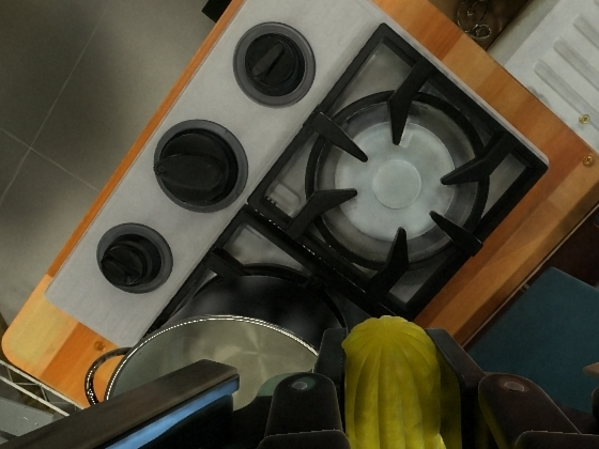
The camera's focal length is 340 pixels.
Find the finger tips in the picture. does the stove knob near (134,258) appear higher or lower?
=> higher
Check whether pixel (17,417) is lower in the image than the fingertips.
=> yes
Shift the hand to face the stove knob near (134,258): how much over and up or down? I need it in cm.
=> 14.9 left and 1.9 up
